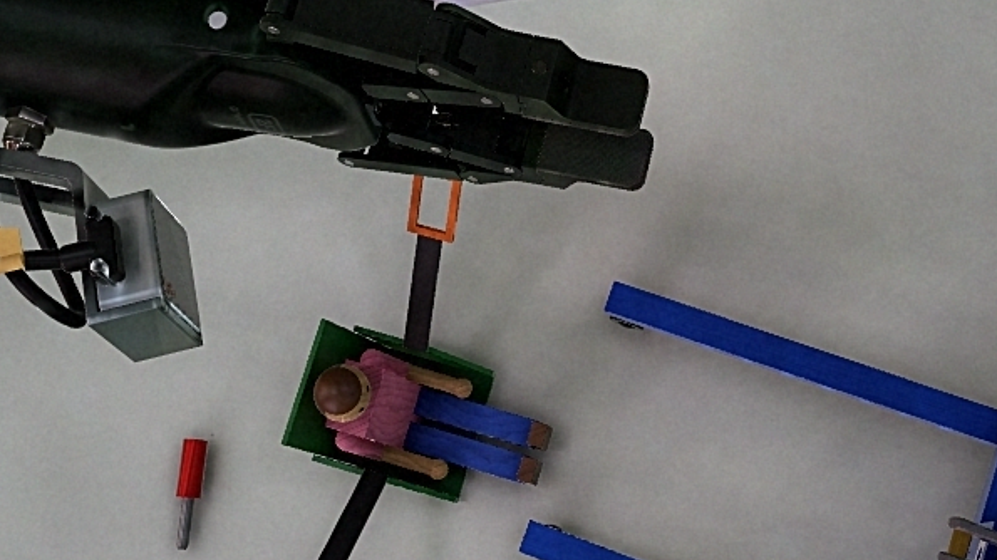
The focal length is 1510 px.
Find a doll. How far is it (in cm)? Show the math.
Position in the image: (369, 411)
Endpoints: (414, 470), (444, 374)
Size in the image = √((444 - 414)² + (470 - 374)²) = 101 px
Actual size ≈ 5.0 cm
Distance = focal length · actual size / size in the image = 1510 · 5.0 / 101 = 74.8 cm
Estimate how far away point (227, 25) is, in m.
0.501
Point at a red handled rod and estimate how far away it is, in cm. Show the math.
Position in the image: (185, 482)
Endpoints: (182, 549), (195, 439)
Size in the image = √((195 - 182)² + (549 - 439)²) = 111 px
Actual size ≈ 5.6 cm
Distance = focal length · actual size / size in the image = 1510 · 5.6 / 111 = 76.2 cm
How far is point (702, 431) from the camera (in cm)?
76.9
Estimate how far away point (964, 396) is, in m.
0.758
